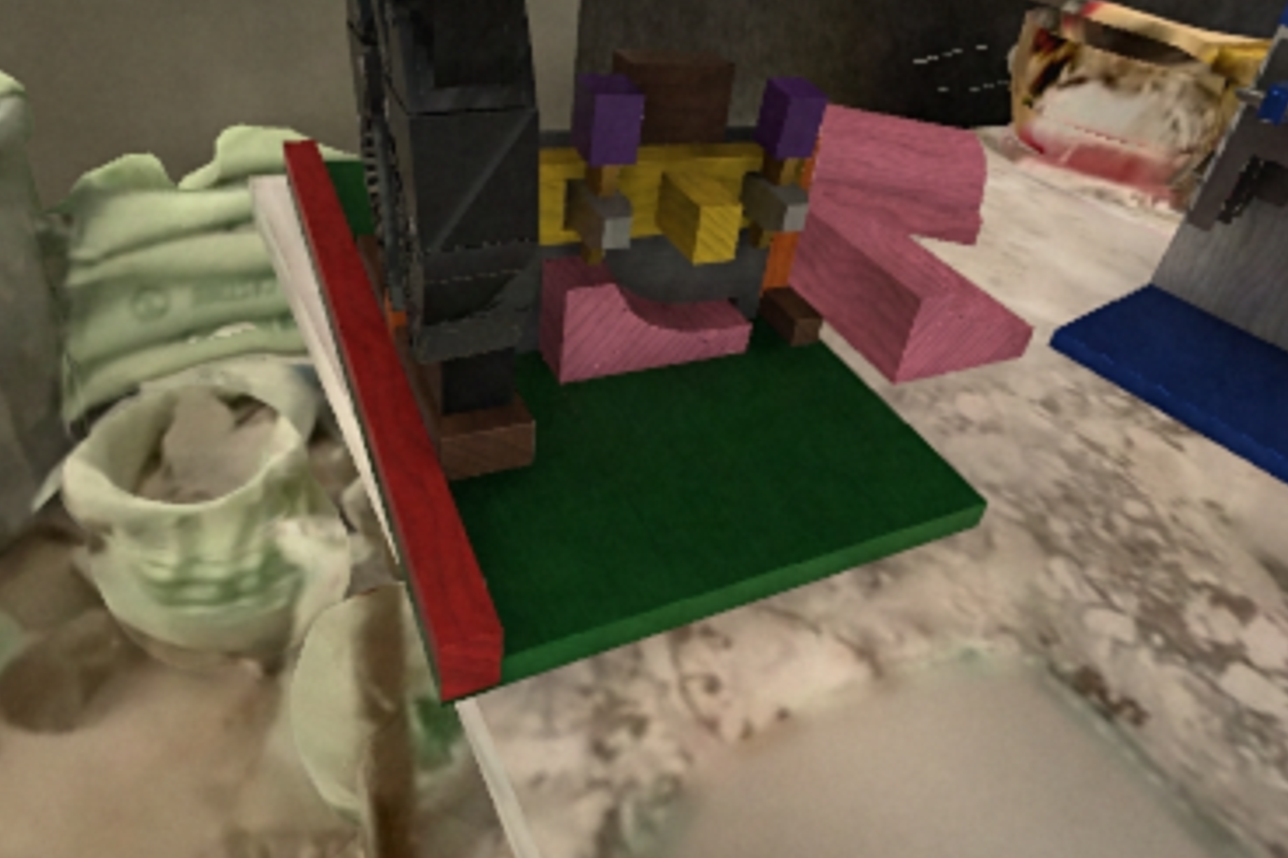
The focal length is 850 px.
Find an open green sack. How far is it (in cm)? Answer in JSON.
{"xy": [274, 555], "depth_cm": 97.0}
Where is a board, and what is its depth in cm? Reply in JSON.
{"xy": [579, 569], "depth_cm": 21.5}
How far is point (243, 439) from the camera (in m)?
1.03
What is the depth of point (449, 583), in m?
0.19
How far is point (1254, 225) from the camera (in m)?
0.38
